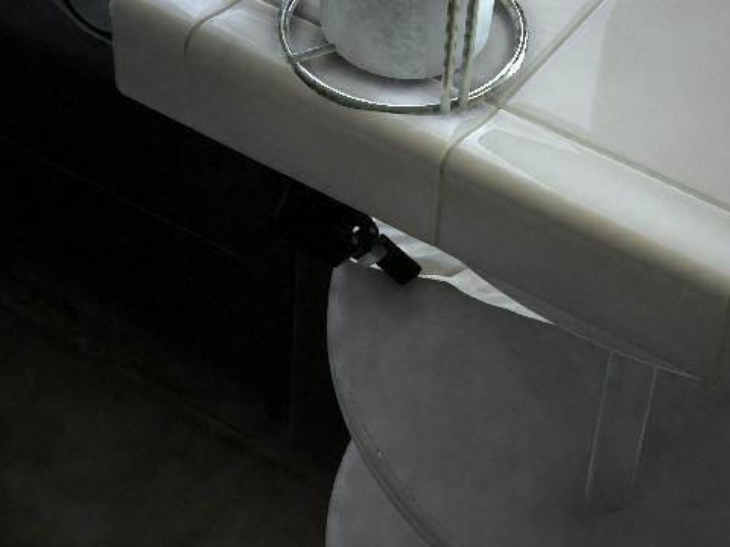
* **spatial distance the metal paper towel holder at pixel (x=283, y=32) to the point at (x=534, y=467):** 0.4 m
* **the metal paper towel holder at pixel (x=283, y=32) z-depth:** 1.0 m
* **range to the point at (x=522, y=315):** 1.3 m
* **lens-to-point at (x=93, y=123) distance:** 1.8 m
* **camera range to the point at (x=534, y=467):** 1.2 m
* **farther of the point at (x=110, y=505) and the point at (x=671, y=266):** the point at (x=110, y=505)
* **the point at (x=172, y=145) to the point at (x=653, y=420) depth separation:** 0.5 m
